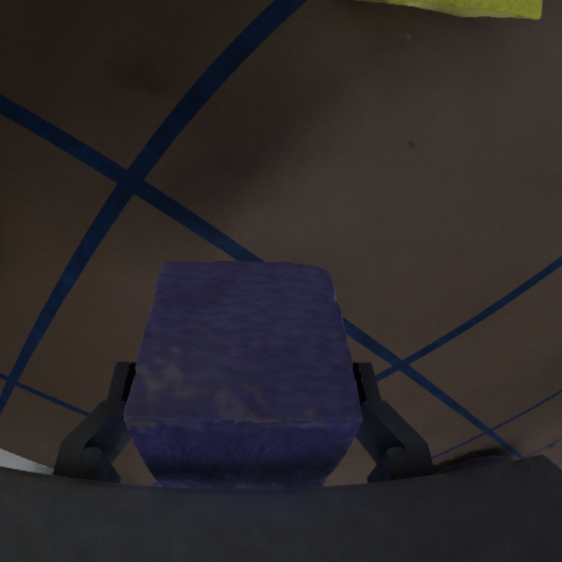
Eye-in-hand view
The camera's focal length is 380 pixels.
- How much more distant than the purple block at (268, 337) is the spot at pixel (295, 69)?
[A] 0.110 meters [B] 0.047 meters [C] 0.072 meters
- B
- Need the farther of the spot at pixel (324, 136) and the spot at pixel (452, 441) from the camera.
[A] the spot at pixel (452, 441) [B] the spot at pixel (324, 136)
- A
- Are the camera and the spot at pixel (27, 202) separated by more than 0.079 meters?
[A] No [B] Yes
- B
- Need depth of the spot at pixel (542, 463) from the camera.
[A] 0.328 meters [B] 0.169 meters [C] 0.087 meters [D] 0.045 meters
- C
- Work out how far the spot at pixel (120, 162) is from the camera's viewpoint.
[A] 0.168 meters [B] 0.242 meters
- A
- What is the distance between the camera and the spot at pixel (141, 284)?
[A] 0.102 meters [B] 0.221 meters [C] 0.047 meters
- B
